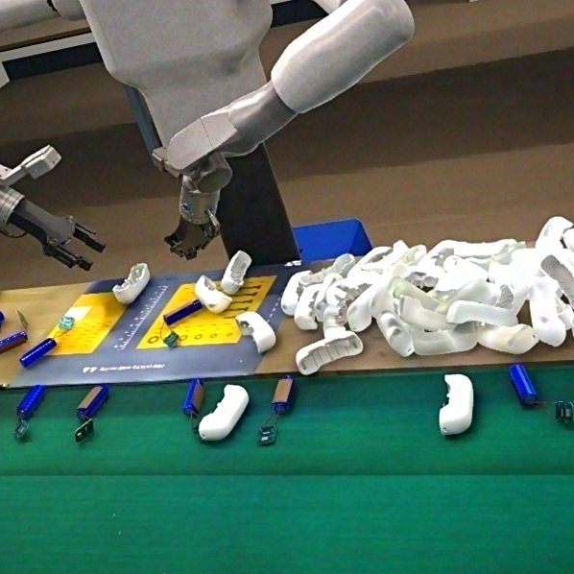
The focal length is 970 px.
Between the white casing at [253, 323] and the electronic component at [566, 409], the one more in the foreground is the electronic component.
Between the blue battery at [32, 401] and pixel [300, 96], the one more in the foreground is pixel [300, 96].
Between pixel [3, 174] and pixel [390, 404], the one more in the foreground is pixel [390, 404].
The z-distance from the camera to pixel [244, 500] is 1.20 meters.
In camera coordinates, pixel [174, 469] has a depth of 1.29 meters.
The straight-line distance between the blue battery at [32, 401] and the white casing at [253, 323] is 0.37 meters.
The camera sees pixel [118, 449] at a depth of 1.37 meters.
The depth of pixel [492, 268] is 1.42 meters.
